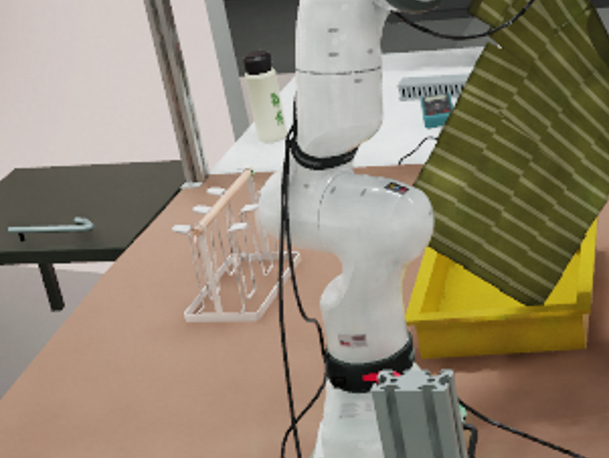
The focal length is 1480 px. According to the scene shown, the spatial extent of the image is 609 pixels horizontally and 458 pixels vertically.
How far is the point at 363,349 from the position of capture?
196.3 centimetres

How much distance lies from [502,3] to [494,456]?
0.62 m

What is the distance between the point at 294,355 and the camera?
2359mm

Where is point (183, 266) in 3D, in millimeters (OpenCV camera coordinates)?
(-222, 69, 2751)

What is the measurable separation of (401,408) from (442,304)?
90.4 centimetres

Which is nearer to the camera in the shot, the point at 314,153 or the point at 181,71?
the point at 314,153

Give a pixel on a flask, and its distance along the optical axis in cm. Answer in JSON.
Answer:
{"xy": [266, 108], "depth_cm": 324.6}

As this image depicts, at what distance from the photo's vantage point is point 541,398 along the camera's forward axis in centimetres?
210.4

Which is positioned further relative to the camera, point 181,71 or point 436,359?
point 181,71

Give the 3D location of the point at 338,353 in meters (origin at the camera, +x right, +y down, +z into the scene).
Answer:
(0.046, 0.167, 1.985)

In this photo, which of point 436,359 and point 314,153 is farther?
point 436,359

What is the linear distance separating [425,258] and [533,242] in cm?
27.9

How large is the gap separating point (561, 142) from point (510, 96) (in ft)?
0.38

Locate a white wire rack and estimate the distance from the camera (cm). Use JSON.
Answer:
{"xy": [237, 185], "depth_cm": 258.2}

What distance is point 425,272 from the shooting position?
93.28 inches

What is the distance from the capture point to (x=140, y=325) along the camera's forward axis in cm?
256.1

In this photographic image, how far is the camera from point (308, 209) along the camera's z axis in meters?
1.91

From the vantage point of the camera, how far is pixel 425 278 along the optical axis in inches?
92.50

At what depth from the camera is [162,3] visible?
2.96 m
